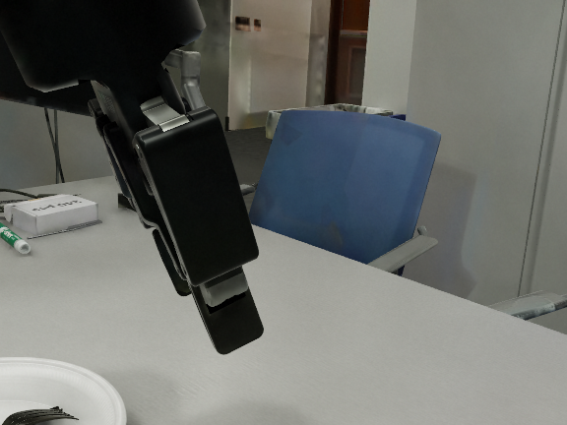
- closer to viewer the green marker located at (12, 238) vs the surface at (31, 3): the surface at (31, 3)
- extra camera distance the small white box located at (77, 212) compared to the surface at (44, 89): 82 cm
- the black plastic fork located at (45, 416) depth: 52 cm
- the surface at (191, 177) camera distance: 21 cm
- depth of the surface at (129, 46): 22 cm
